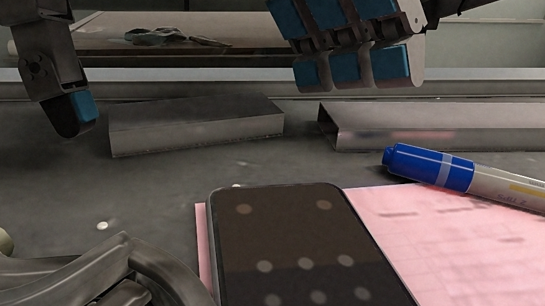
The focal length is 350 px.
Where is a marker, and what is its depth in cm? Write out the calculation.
Position in the image: (495, 179)
Endpoints: (466, 192), (474, 162)
Span in the image = sqrt((474 - 466)^2 + (192 - 162)^2) = 31 px
Actual span: about 1.8 cm
Depth = focal length * actual span / span in the image = 350 * 1.8 / 31 = 20.3 cm
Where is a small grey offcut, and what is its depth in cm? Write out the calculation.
Position in the image: (170, 132)
Endpoints: (108, 131), (281, 110)
Span in the image = sqrt((281 - 108)^2 + (131 - 110)^2) = 174 px
Actual span: about 12.3 cm
Depth = focal length * actual span / span in the image = 350 * 12.3 / 174 = 24.7 cm
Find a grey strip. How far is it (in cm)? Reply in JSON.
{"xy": [458, 119], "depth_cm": 26.0}
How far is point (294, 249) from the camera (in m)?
0.15
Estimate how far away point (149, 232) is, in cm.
17.4
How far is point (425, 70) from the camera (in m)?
0.37
